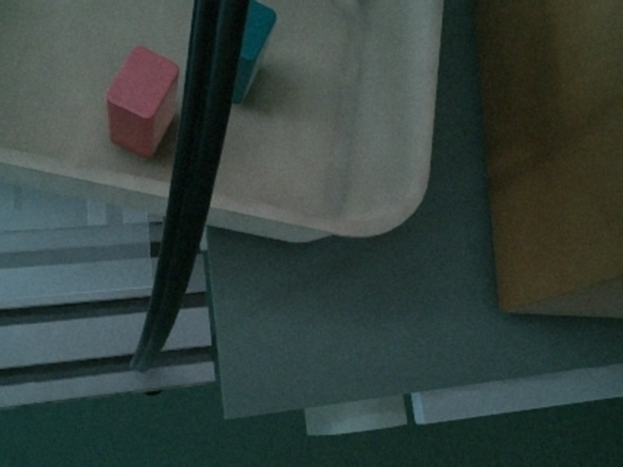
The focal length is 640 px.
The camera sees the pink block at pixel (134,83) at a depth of 31.0 cm.
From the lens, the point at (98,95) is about 35.8 cm away.
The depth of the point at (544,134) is 35.4 cm.
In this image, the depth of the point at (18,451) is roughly 99.2 cm.
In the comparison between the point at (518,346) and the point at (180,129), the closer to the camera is the point at (180,129).
